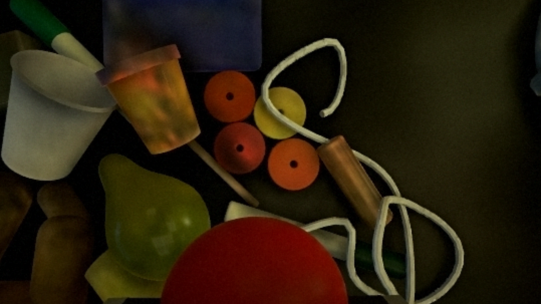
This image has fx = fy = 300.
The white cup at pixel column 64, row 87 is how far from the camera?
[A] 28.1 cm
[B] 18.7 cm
[B]
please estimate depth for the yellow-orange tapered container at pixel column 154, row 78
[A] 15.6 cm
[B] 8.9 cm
[A]
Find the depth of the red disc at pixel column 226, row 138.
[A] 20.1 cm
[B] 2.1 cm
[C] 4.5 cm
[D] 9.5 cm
[A]
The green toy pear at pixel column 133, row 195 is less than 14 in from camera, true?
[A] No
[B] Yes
[B]
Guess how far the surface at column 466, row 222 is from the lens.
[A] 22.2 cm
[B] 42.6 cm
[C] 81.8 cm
[A]
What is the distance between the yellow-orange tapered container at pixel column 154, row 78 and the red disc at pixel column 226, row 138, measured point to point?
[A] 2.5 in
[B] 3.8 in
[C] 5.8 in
[A]
